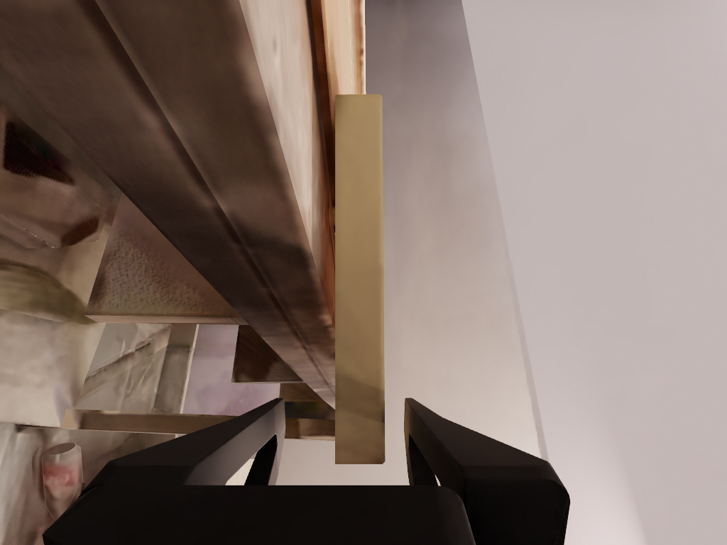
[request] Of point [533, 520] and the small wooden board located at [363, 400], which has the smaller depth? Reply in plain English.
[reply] The nearer one is point [533, 520].
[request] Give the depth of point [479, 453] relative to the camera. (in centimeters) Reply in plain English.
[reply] Its depth is about 8.7 cm.
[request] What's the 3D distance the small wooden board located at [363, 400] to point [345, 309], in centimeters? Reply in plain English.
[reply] I get 3.3 cm.
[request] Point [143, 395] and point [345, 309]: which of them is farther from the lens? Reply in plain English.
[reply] Point [143, 395] sits farther back.
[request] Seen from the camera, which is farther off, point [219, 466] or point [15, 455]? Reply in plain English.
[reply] Farther: point [15, 455]
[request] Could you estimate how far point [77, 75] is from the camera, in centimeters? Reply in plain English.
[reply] Looks like 7.1 cm.
